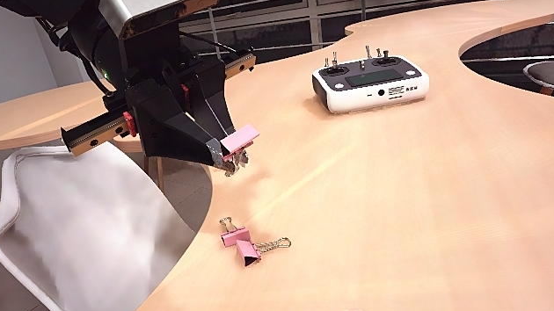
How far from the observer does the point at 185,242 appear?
0.714 metres

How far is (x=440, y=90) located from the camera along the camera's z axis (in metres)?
0.691

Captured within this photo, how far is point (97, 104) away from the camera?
1.065 metres

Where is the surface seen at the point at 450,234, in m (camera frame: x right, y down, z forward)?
(0.142, 0.066, 0.327)

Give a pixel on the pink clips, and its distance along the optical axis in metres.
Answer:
(244,249), 0.320 metres

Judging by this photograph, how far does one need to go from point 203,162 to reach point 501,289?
0.221 meters

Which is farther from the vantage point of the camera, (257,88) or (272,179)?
(257,88)

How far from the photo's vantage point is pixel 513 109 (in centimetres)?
56.1

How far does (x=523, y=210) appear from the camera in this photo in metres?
0.346

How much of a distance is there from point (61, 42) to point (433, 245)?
0.367 meters

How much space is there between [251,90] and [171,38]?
0.639m

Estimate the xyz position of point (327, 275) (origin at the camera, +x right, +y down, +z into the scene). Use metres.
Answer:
(0.038, 0.095, 0.296)

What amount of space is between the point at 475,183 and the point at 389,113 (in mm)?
241

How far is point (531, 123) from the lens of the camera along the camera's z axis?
51.0 centimetres

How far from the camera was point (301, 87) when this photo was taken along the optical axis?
0.863 m

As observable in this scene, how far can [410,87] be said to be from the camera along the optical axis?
636 millimetres

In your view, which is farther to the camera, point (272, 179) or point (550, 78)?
point (550, 78)

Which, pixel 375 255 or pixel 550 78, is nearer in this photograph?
pixel 375 255
